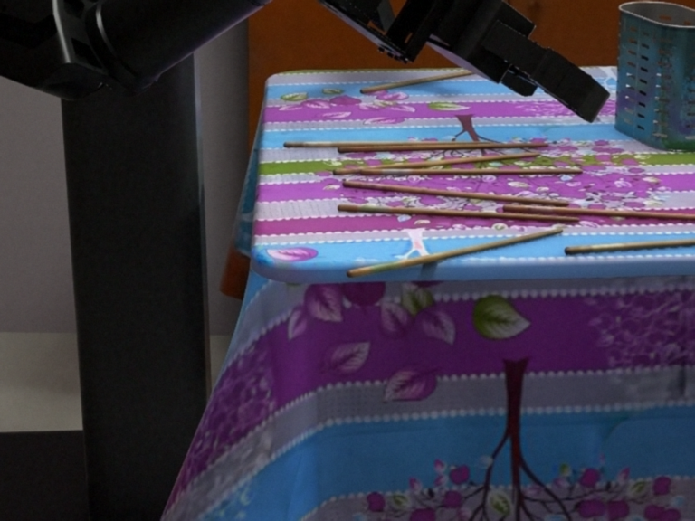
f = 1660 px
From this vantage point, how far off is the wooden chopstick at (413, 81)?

Approx. 2.10 m.

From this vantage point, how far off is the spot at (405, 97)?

Approx. 2.05 m.

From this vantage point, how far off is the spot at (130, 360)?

Approx. 1.79 m.

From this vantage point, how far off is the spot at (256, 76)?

Approx. 2.61 m.

